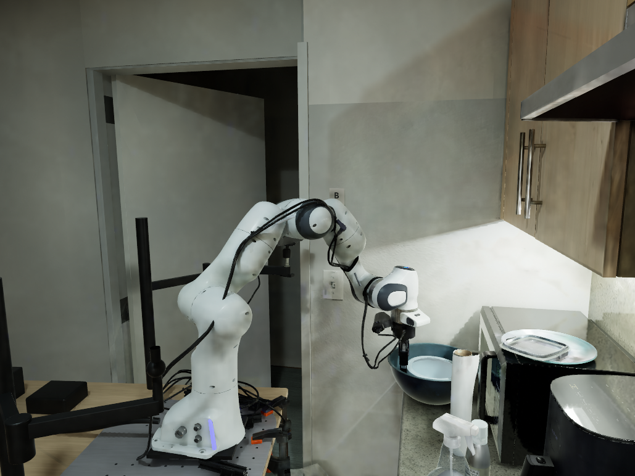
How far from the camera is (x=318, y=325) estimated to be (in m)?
1.710

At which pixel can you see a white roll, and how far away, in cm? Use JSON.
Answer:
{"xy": [460, 386], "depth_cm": 112.3}

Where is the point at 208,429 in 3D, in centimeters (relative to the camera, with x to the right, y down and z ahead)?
(-25.6, 45.3, 105.5)

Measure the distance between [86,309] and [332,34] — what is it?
5.274ft

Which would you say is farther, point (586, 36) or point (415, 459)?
point (415, 459)

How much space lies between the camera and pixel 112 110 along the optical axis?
6.608 feet

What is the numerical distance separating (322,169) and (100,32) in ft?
3.622

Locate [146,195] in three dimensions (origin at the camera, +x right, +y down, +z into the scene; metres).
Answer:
(-0.810, -0.201, 2.126)

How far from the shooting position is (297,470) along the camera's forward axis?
5.864ft

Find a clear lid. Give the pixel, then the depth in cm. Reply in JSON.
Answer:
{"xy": [515, 343], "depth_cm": 114.1}

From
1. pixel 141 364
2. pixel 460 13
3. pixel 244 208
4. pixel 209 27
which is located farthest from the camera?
pixel 244 208

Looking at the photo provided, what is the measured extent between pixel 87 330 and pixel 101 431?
39.47 inches

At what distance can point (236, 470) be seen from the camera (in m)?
1.008

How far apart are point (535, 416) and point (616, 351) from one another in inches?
11.03

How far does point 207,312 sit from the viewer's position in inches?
38.90

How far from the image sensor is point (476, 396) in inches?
57.39

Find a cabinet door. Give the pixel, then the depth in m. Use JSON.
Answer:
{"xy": [578, 216], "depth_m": 0.772}

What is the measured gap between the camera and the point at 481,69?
1.442 metres

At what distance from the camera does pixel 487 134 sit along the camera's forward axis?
1.467 metres

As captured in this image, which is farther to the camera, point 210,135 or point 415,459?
point 210,135
